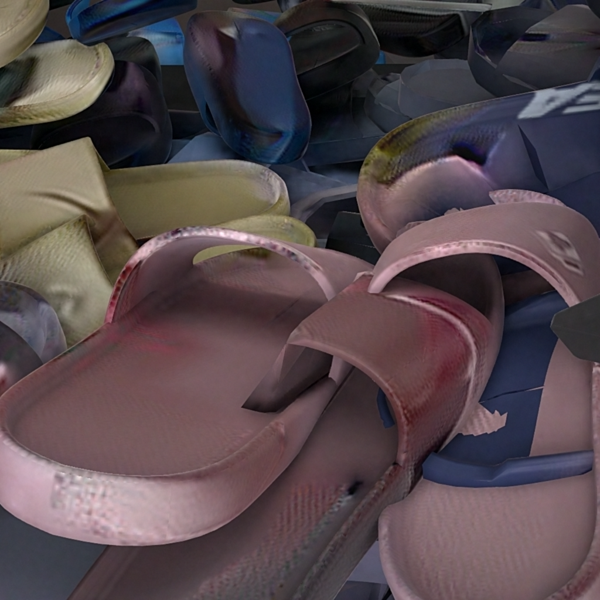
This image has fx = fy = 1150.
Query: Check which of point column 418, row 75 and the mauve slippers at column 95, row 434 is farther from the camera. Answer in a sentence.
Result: Of point column 418, row 75 and the mauve slippers at column 95, row 434, the more remote from the camera is point column 418, row 75.
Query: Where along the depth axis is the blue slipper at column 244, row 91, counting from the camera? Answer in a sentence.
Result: Along the camera's viewing axis, the blue slipper at column 244, row 91 is 0.849 m out.
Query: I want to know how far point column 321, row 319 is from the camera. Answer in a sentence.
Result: Point column 321, row 319 has a depth from the camera of 0.423 m.
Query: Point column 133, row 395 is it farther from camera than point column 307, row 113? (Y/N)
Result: N
